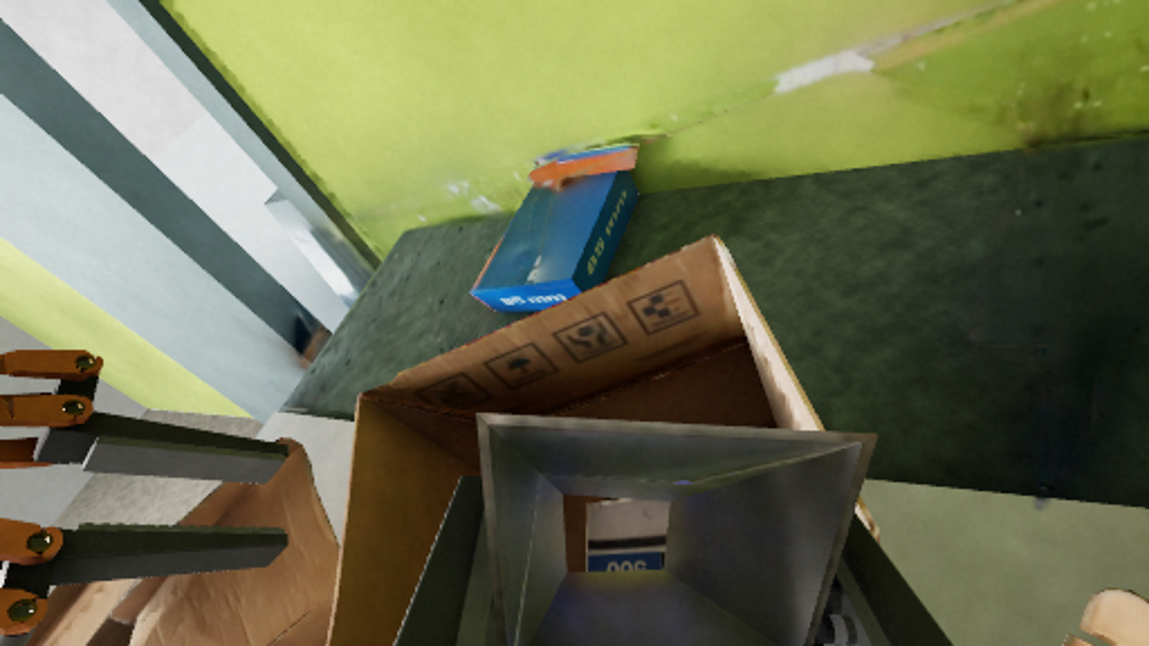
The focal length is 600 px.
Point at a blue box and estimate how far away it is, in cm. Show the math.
Location: (550, 245)
Edges: (524, 311), (606, 146)
Size in the image = √((606 − 524)² + (311 − 146)²) = 184 px
Real size ≈ 24.8 cm
Depth = focal length × real size / size in the image = 600 × 24.8 / 184 = 80.9 cm
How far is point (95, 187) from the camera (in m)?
1.278
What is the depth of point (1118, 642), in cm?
25.5
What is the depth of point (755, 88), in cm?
70.0
